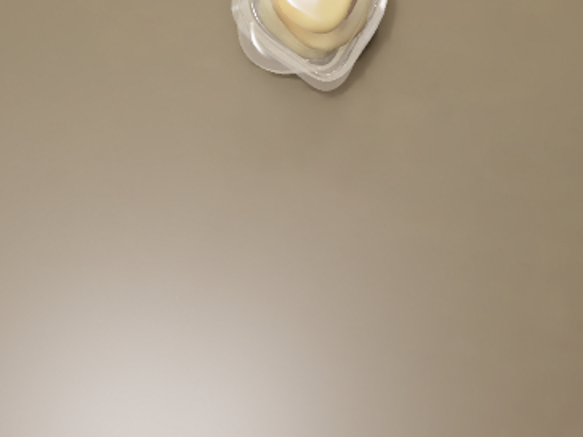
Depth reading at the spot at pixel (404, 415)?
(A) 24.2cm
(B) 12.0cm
A
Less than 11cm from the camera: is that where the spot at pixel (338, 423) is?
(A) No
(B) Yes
A
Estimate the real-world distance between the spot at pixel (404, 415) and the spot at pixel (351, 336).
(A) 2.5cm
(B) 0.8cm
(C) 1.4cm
A
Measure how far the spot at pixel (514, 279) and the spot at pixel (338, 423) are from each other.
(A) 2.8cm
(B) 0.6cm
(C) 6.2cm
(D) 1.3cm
C
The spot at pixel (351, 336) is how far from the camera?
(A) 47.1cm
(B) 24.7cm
B
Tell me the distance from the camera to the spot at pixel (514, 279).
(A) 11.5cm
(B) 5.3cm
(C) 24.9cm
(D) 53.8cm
C
